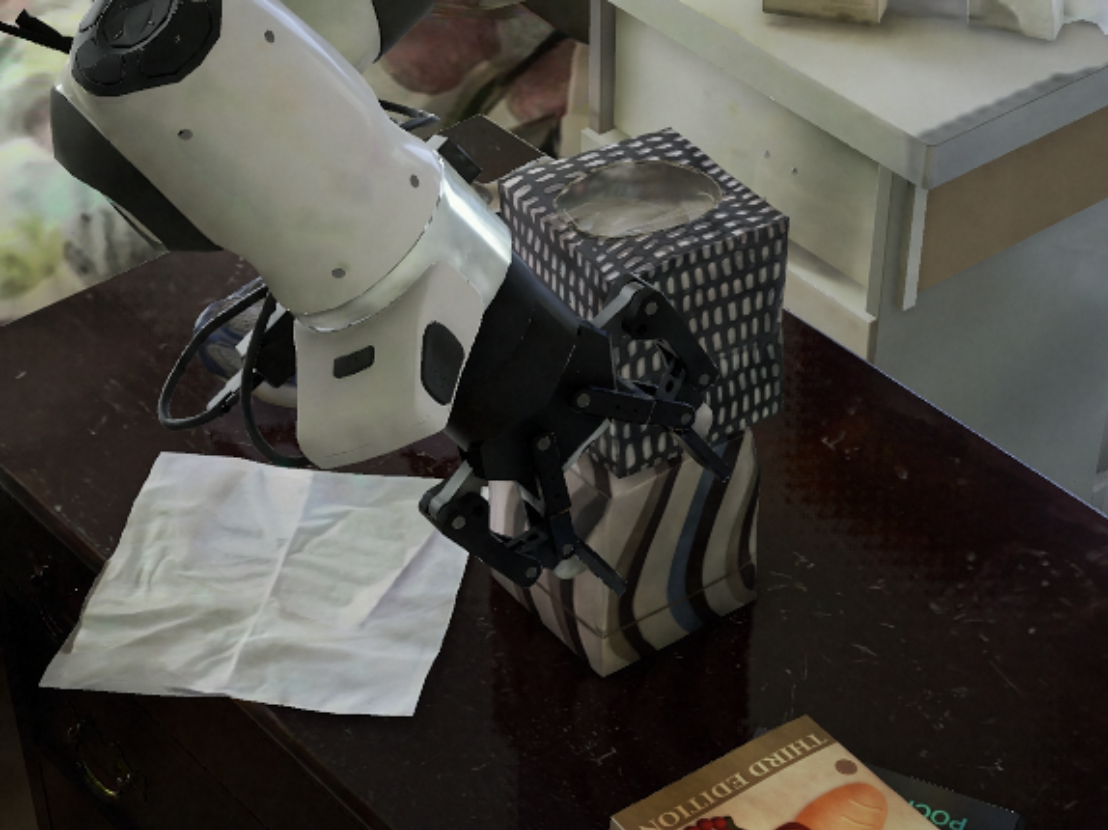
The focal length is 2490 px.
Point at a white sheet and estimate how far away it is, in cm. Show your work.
Location: (230, 562)
Endpoints: (102, 568), (455, 600)
Size in pixels = √((455 − 102)² + (600 − 568)²) = 354 px
True size ≈ 20.9 cm
Distance = focal length × true size / size in pixels = 2490 × 20.9 / 354 = 147.0 cm
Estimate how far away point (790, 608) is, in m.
1.45
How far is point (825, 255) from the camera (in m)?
2.23
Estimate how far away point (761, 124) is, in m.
2.22
